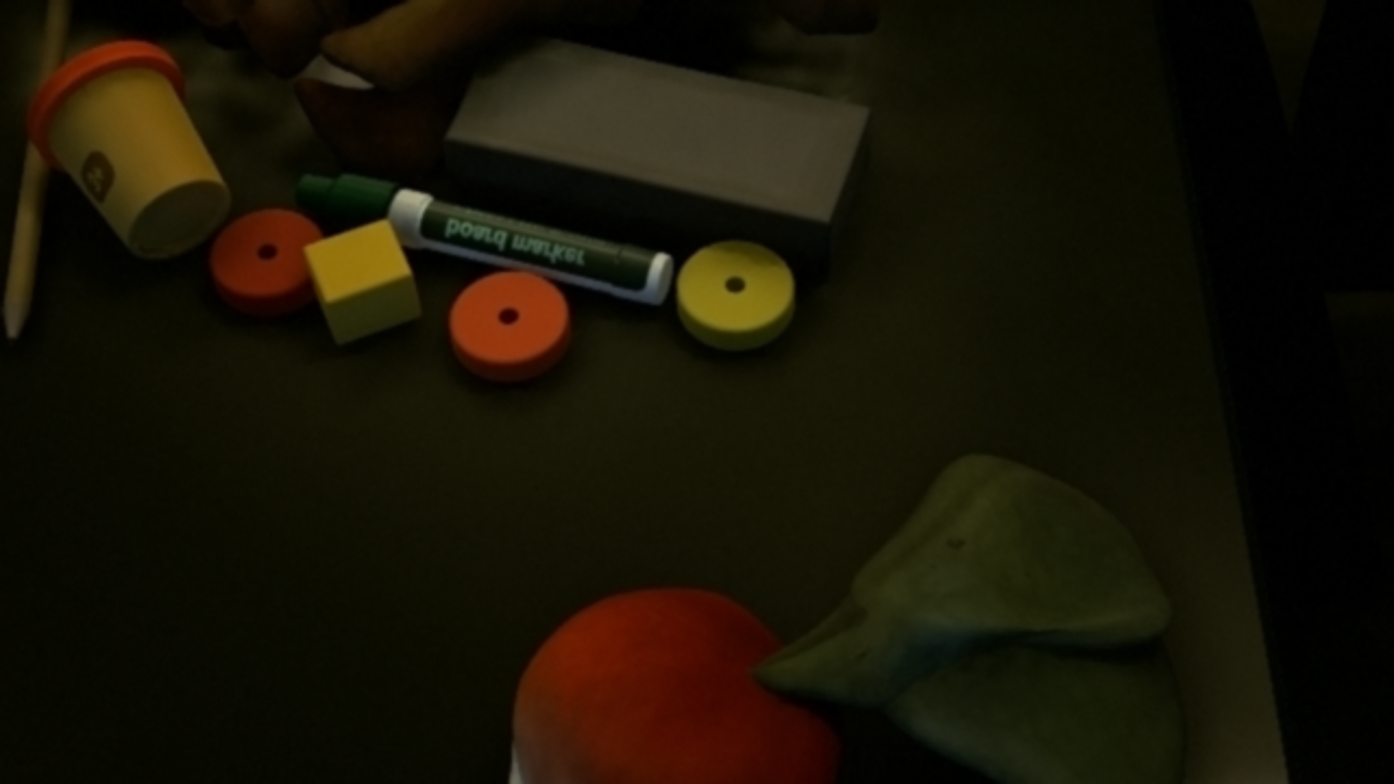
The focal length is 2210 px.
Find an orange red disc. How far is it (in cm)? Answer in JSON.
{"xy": [268, 279], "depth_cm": 68.8}
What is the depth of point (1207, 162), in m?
1.521
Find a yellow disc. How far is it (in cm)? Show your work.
Position in the image: (728, 299)
Endpoints: (677, 296), (795, 296)
Apparent size = 795 − 677 = 118 px
True size ≈ 3.6 cm
Distance = focal length × true size / apparent size = 2210 × 3.6 / 118 = 67.4 cm
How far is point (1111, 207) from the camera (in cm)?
70.7
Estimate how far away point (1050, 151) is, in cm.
72.2
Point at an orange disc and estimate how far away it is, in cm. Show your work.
Position in the image: (512, 336)
Endpoints: (448, 326), (570, 326)
Apparent size = 570 − 448 = 122 px
True size ≈ 3.7 cm
Distance = focal length × true size / apparent size = 2210 × 3.7 / 122 = 67.0 cm
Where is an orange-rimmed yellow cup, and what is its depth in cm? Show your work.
Position in the image: (103, 151)
Endpoints: (91, 82), (187, 250)
Apparent size = √((187 − 91)² + (250 − 82)²) = 193 px
True size ≈ 6.0 cm
Distance = focal length × true size / apparent size = 2210 × 6.0 / 193 = 68.7 cm
